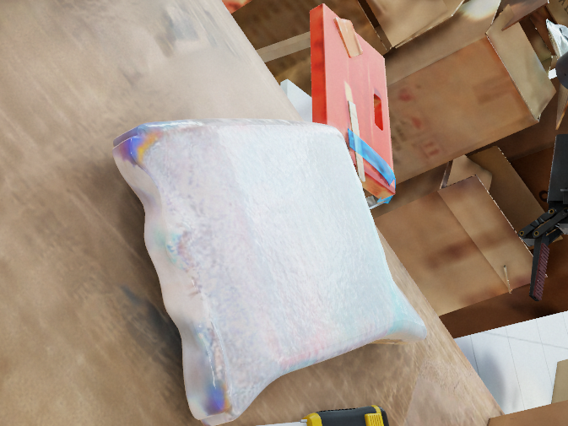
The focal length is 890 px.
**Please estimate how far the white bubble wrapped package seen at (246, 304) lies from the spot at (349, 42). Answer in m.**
approximately 1.2 meters

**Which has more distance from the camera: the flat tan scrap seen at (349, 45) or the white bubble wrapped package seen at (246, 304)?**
the flat tan scrap

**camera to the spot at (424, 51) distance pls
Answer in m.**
approximately 2.2 meters

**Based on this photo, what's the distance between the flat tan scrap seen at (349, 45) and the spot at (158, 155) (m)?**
approximately 1.1 meters

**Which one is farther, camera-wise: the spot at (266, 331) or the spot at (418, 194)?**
the spot at (418, 194)

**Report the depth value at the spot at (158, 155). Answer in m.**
approximately 0.7 meters

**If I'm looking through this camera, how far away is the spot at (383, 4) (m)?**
approximately 2.2 meters

